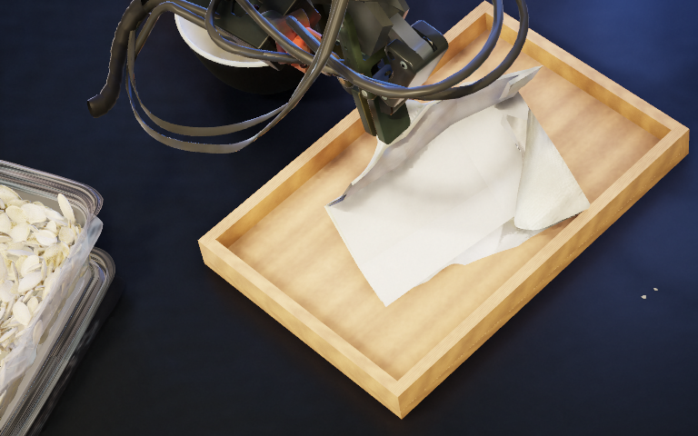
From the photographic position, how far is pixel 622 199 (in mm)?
1297

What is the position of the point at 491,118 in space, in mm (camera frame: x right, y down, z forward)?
(90, -63, 1296)

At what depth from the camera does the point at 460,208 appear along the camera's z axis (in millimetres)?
1294

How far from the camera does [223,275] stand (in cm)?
131.3

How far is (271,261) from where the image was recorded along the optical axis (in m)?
1.310

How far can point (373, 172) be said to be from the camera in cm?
121.8

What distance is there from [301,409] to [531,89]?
11.13 inches

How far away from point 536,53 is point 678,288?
0.206m

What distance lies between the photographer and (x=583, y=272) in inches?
50.63

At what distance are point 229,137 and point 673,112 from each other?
0.300 m

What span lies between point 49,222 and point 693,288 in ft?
1.335

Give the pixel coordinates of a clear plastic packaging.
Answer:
[54,371]

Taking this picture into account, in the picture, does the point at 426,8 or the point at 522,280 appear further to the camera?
the point at 426,8

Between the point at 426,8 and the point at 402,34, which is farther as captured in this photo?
the point at 426,8

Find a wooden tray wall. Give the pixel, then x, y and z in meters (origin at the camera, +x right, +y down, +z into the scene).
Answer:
(336,136), at (-0.008, -0.054, 1.344)

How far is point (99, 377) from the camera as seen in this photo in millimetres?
1280

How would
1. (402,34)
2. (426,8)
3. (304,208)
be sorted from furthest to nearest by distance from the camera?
(426,8)
(304,208)
(402,34)

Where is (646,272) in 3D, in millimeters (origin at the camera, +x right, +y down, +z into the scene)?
(187, 34, 1280)

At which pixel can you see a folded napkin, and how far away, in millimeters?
(462, 193), 1295 millimeters

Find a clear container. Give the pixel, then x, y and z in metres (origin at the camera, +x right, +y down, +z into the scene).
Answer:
(51, 310), at (-0.180, 0.056, 1.231)

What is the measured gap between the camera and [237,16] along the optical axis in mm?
1008
